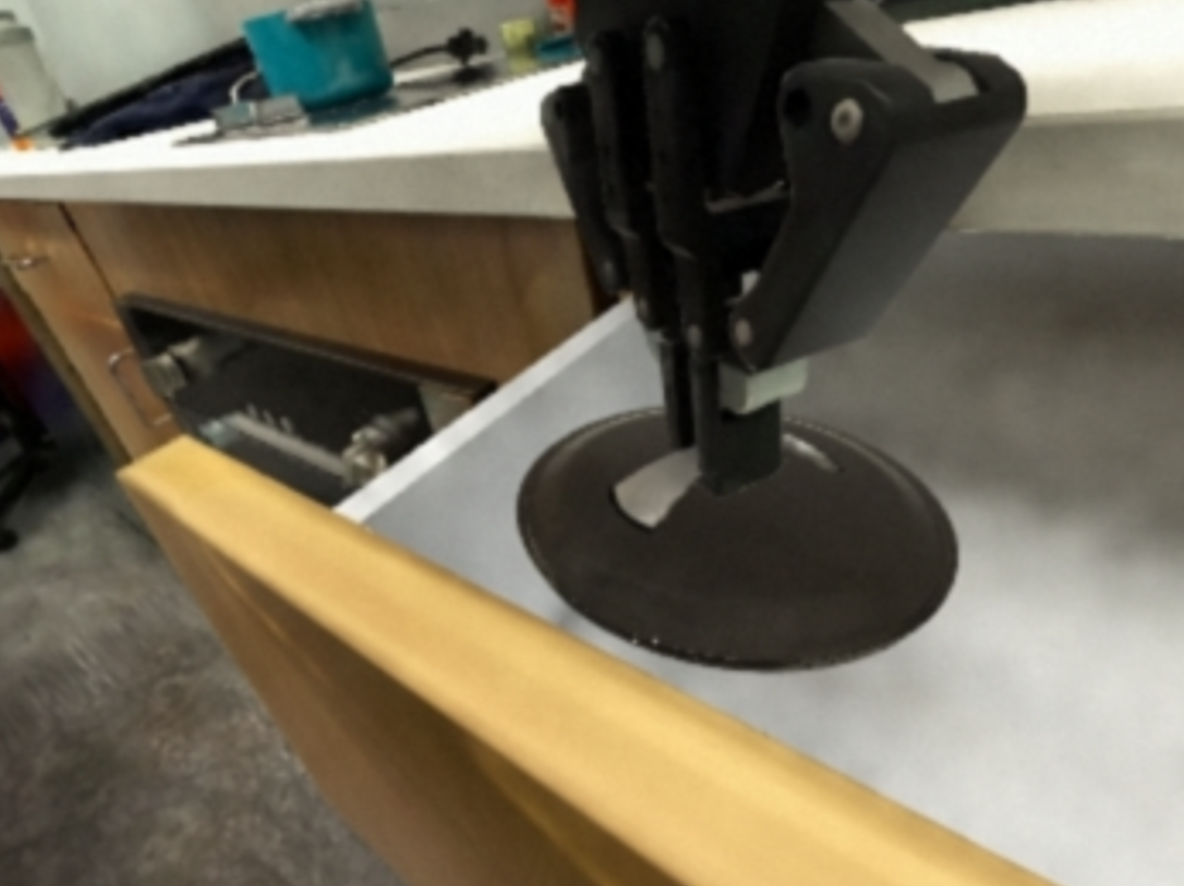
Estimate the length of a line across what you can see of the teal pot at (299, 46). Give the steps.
Real size ~ 10.5 cm
Edges: (264, 72), (382, 39)
Size in the image = sqrt((382 - 264)**2 + (72 - 39)**2) = 123 px
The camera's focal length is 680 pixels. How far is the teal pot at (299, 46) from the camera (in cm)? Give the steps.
Distance from the camera = focal length * real size / size in the image = 680 * 10.5 / 123 = 58.0 cm
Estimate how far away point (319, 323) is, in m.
0.51
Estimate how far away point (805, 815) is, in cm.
7.4
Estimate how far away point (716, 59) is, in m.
0.12
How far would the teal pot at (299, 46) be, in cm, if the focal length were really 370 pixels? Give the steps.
Distance from the camera = focal length * real size / size in the image = 370 * 10.5 / 123 = 31.6 cm
